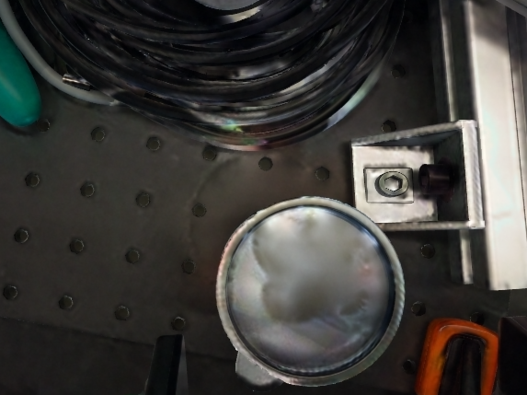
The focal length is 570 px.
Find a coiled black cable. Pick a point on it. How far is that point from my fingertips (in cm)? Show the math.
Where the fingertips would meet: at (332, 336), depth ≈ 16.8 cm
Coiled black cable: at (101, 44), depth ≈ 23.2 cm
Ahead = object depth − fingertip depth = 23.2 − 16.8 = 6.4 cm
Right of the fingertips ≈ -8.0 cm
Down from the fingertips ≈ -10.3 cm
Total distance = √(ahead² + right² + down²) = √(6.4² + (-8.0)² + (-10.3)²) = 14.5 cm
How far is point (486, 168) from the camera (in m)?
0.210
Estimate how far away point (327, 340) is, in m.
0.200
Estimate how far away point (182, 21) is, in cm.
23.2
